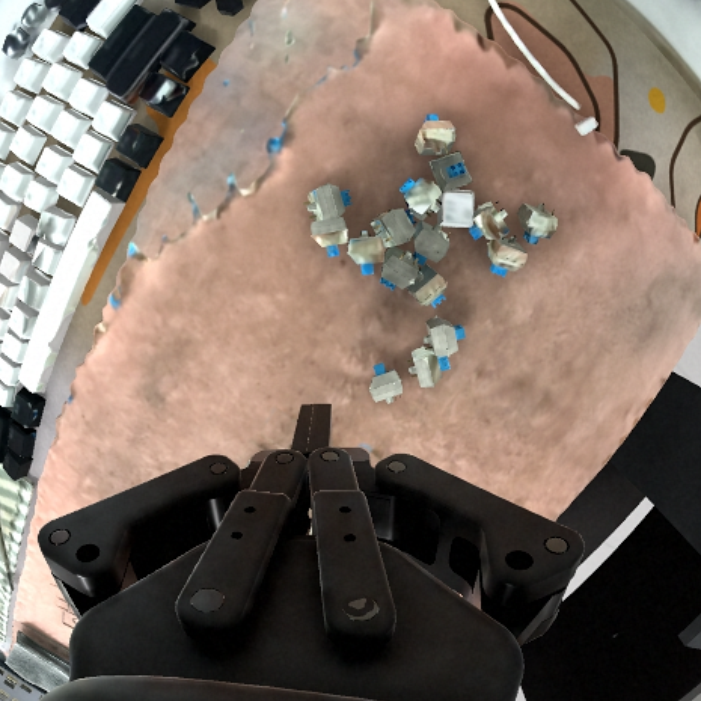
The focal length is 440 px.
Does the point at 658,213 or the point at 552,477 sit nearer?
the point at 658,213

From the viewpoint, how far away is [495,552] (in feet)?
0.262

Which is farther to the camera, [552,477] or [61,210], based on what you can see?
[552,477]

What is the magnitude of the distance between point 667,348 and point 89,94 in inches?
12.87

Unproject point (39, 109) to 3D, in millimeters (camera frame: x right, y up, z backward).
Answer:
(-146, 114, -147)

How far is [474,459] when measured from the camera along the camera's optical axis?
21.9 cm

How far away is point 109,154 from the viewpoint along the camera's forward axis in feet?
0.545

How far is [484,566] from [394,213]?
131 millimetres

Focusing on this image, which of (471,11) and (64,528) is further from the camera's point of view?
(471,11)

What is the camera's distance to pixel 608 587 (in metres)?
0.593

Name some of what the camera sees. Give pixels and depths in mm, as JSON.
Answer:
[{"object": "blue stem switch", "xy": [436, 143], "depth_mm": 160}]

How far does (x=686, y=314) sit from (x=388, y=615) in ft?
0.801

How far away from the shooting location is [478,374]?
20.5cm

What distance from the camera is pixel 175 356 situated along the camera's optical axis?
0.638 feet

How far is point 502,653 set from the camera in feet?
0.191

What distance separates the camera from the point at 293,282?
18.7 centimetres

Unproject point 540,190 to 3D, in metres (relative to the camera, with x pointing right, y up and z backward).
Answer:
(0.088, 0.073, -0.180)

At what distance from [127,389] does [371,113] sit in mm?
173
